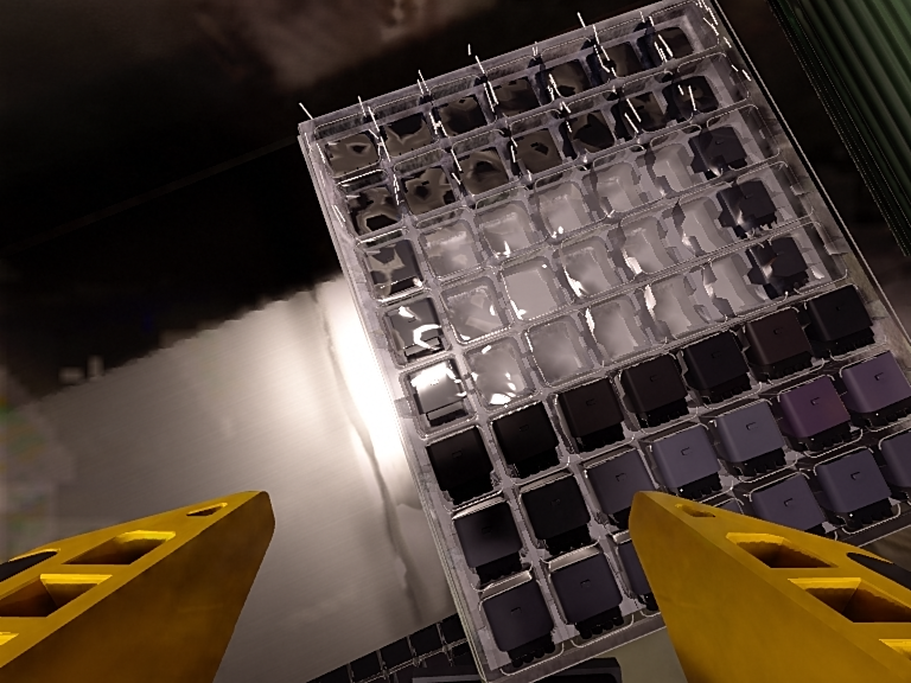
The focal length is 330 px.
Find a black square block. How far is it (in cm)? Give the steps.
Pixel: (849, 327)
Opposite edges: (826, 293), (848, 351)
Size in the image = √((848 − 826)² + (351 − 293)²) = 62 px
Physical size ≈ 5.5 cm
Distance = focal length × physical size ÷ size in the image = 330 × 5.5 ÷ 62 = 29.3 cm
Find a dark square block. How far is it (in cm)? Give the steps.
Pixel: (532, 440)
Opposite edges: (500, 452), (553, 430)
Size in the image = √((553 − 500)² + (452 − 430)²) = 57 px
Physical size ≈ 4.9 cm
Distance = focal length × physical size ÷ size in the image = 330 × 4.9 ÷ 57 = 28.4 cm
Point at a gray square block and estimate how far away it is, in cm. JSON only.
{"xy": [753, 451], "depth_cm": 27.7}
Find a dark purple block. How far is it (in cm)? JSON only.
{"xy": [820, 401], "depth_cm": 28.0}
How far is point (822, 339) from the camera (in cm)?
29.4
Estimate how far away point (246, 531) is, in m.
0.078
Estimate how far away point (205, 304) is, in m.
0.390
